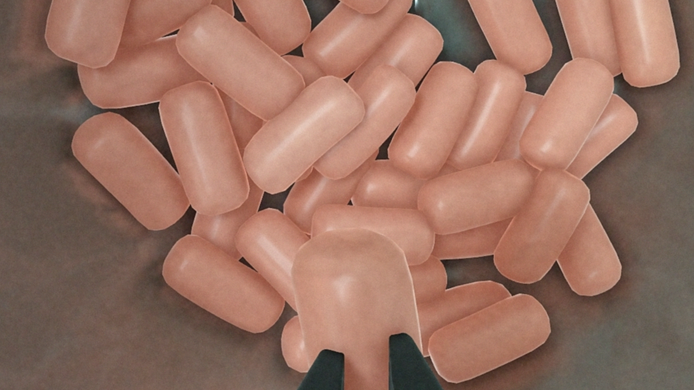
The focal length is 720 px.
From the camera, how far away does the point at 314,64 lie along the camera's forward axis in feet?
0.733

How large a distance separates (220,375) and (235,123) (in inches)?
2.99

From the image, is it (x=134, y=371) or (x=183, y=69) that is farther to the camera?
(x=183, y=69)

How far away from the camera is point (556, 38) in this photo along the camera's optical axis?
25.4 centimetres

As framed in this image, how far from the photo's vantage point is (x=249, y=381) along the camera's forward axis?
8.63 inches

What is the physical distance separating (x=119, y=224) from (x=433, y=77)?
0.357 ft

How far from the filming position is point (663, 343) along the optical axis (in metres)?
0.219

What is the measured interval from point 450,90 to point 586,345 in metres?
0.094

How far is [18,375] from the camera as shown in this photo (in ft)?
0.525

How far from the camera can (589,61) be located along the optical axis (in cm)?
23.1

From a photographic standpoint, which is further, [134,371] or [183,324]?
[183,324]

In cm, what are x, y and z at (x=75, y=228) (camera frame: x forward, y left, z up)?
(20.3, 7.6, -0.9)

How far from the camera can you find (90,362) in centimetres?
18.3

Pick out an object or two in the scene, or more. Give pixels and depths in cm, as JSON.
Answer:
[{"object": "pink sausage", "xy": [646, 5], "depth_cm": 22.7}]

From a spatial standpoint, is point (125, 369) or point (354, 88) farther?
point (354, 88)

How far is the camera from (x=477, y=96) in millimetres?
238

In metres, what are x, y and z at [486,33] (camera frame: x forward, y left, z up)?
(0.238, -0.047, 0.054)

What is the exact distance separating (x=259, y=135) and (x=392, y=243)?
0.107 m
